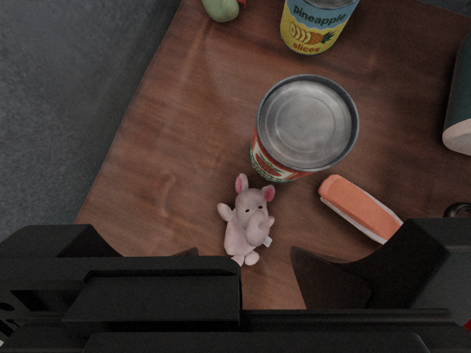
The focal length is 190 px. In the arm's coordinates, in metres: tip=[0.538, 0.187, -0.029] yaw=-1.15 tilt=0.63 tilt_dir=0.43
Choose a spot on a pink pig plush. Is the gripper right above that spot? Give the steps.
Pink pig plush: pixel (242, 231)
Where the gripper would land: (243, 243)
Offset right in the picture ≈ -0.001 m
Offset up in the picture ≈ 0.010 m
Picture right, in the arm's axes = (cos(yaw), sin(yaw)) = (cos(-1.15), sin(-1.15)) = (0.408, -0.913)
Picture up, in the arm's axes = (-sin(yaw), cos(yaw)) = (0.913, 0.408)
Move = offset right × picture right + offset up × picture up = -0.001 × (0.408, -0.913) + 0.010 × (0.913, 0.408) = (0.009, 0.005) m
Goal = tip + move = (0.538, 0.187) + (0.009, 0.005) = (0.547, 0.192) m
Length of the move = √(0.009² + 0.005²) = 0.010 m
Lined up (within 0.02 m)? 0.010 < 0.02, so yes
